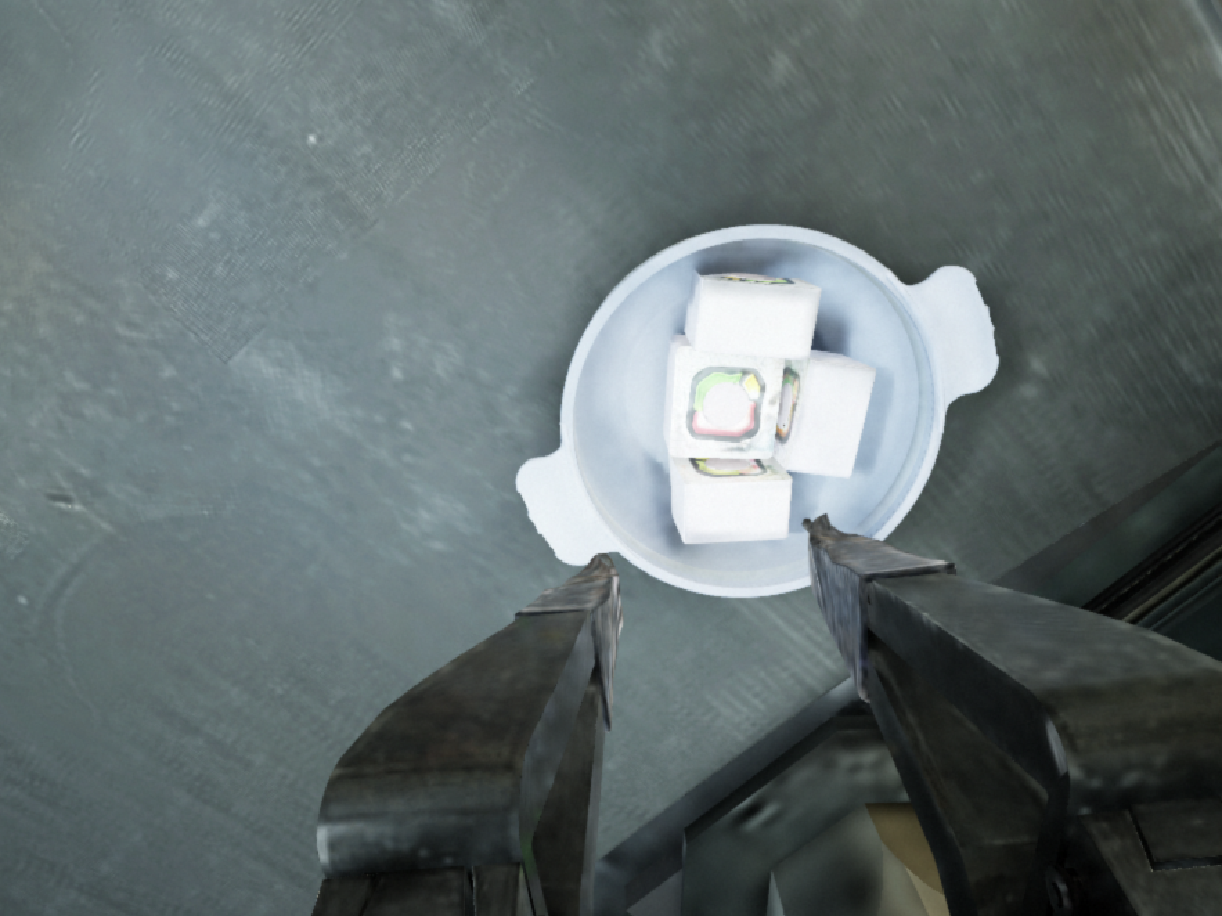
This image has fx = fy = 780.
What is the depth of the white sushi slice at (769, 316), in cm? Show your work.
Physical span ~ 4.3 cm
Edges: (688, 309), (816, 320)
Span in pixels = sqrt((816 - 688)**2 + (320 - 309)**2) = 128 px
Distance from the camera = focal length * physical span / span in pixels = 780 * 4.3 / 128 = 26.2 cm
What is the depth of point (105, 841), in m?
0.362
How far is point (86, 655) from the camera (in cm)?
32.3
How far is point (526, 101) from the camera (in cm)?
25.3
